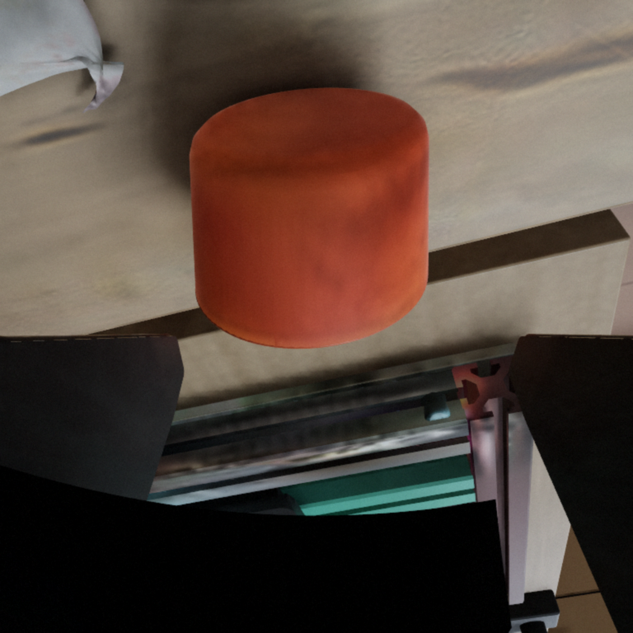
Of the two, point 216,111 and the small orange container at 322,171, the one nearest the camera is the small orange container at 322,171.
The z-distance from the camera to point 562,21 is 16.2 centimeters.
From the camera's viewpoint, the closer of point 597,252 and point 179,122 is point 179,122.
